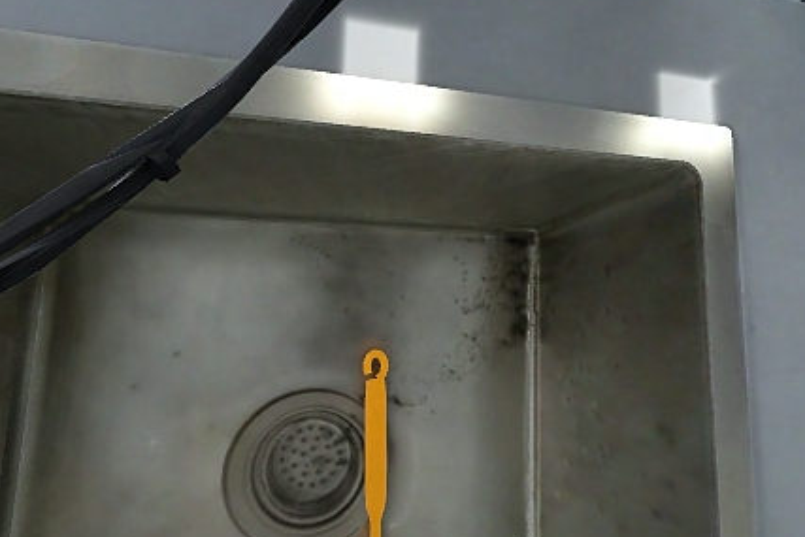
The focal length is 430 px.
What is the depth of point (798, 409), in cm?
21.1
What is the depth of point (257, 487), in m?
0.30
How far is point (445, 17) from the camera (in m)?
0.19
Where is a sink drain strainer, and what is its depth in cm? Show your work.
Location: (298, 451)
Edge pixels: (252, 468), (363, 468)
Span in pixels = 363 - 252 = 111 px
Real span: about 7.7 cm
Distance = focal length * real span / span in pixels = 430 * 7.7 / 111 = 29.8 cm
